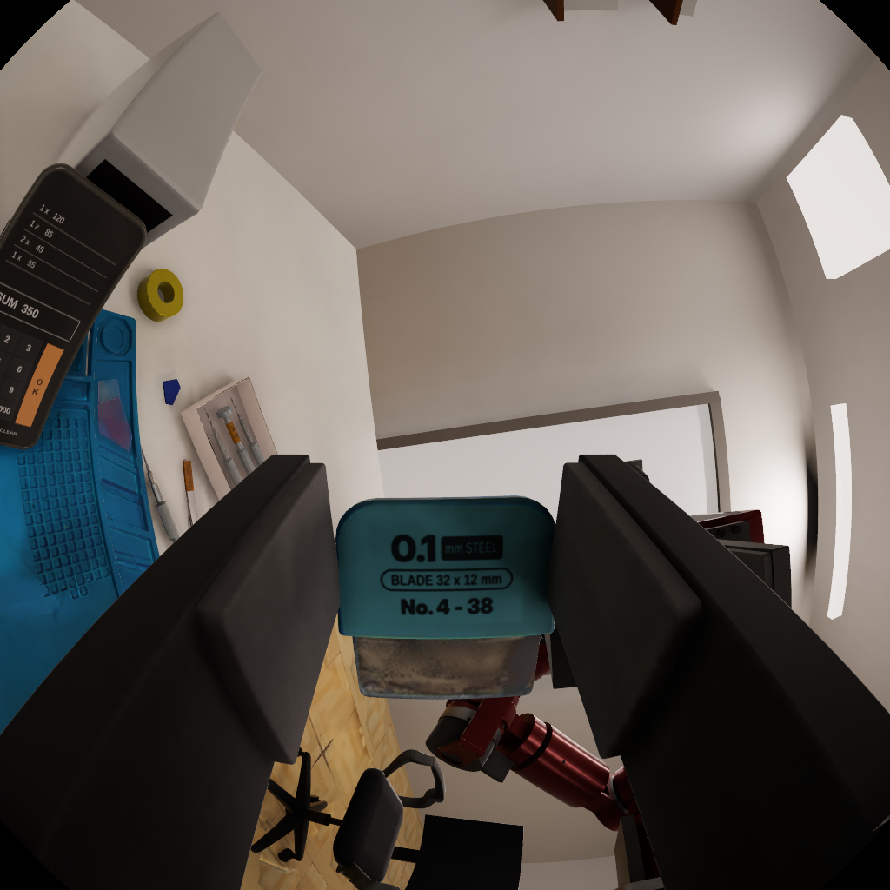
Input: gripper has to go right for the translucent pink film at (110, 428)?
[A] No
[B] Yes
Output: [A] No
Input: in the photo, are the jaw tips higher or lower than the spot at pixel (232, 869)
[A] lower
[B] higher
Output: [B] higher
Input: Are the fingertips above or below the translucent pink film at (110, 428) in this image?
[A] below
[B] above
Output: [A] below
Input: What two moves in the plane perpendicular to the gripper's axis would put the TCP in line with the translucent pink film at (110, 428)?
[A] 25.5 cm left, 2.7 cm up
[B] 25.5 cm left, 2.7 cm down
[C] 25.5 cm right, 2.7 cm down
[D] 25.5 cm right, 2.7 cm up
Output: [B] 25.5 cm left, 2.7 cm down
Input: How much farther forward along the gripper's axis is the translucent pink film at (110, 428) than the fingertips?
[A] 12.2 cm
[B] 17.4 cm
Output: [B] 17.4 cm
